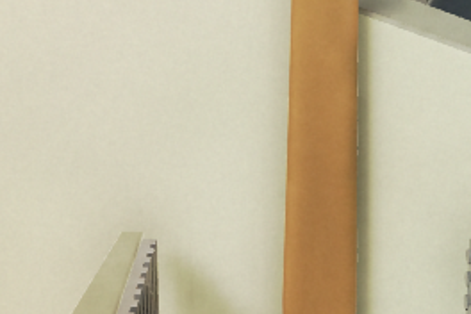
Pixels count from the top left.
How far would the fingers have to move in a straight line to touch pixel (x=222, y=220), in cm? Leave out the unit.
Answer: 2.3
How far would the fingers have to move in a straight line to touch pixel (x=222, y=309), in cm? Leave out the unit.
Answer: 2.9
